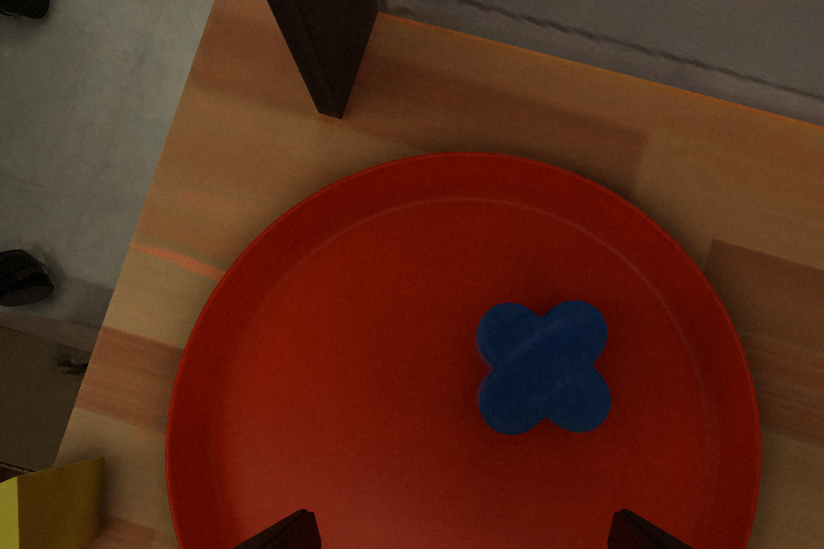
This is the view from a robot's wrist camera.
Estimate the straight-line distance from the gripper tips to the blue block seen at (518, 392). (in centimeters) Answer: 5.3
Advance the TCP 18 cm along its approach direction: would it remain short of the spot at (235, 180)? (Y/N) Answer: N
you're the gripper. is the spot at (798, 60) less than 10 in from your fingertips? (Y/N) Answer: Y
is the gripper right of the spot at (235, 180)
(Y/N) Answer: Y
